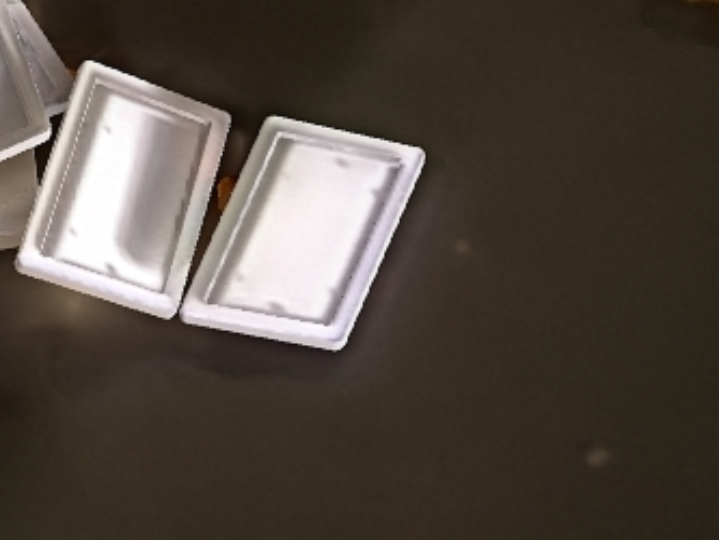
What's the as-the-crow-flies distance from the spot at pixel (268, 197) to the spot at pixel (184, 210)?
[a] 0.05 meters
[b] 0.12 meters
b
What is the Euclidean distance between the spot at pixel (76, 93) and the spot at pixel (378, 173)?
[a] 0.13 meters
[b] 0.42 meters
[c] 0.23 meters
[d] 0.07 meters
b
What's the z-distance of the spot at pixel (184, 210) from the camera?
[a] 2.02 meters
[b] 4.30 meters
b
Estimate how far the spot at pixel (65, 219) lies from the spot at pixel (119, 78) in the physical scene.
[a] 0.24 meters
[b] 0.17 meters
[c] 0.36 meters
a
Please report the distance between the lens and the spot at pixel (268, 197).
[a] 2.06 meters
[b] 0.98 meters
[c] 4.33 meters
c
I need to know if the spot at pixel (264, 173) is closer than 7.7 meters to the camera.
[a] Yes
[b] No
a
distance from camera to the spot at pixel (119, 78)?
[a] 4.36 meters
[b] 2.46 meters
a
